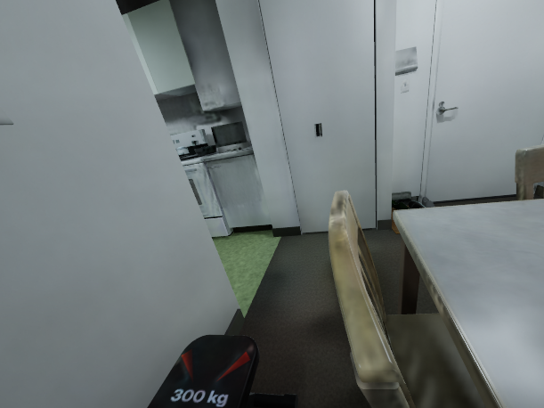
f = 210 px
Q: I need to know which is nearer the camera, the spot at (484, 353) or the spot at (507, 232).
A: The nearer one is the spot at (484, 353).
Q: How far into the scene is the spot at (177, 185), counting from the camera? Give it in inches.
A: That's 38.2 in.
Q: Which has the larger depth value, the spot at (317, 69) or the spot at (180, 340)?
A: My answer is the spot at (317, 69).
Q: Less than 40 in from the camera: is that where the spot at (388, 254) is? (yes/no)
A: No
